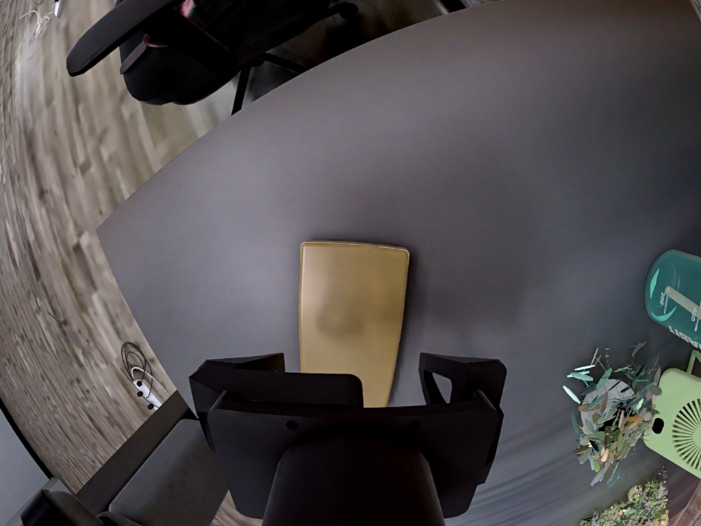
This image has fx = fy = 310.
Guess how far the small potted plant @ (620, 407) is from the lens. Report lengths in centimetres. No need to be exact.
Around 19 centimetres.
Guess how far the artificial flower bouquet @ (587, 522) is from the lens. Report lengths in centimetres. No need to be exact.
Around 28 centimetres.
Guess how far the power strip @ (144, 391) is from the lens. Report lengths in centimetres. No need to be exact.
Around 127 centimetres.
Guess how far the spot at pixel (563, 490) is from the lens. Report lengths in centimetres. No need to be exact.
Around 28 centimetres.
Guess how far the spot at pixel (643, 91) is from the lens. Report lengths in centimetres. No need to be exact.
Around 17 centimetres.
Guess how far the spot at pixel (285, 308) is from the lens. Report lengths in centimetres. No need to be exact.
Around 25 centimetres.
